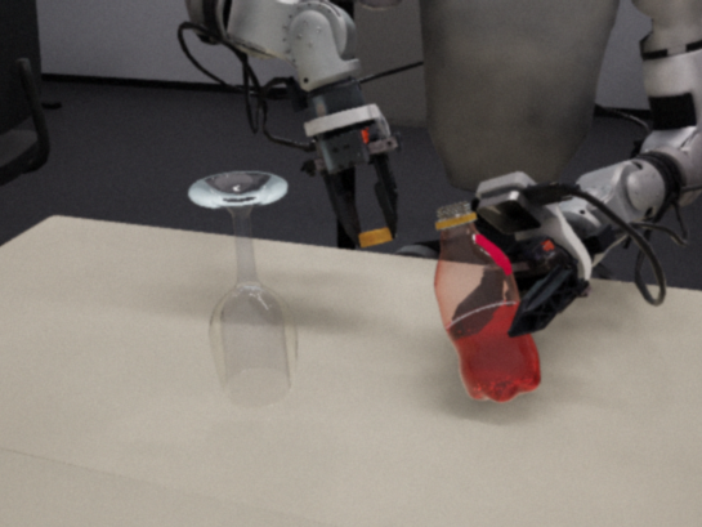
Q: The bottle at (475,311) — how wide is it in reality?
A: approximately 6.0 centimeters
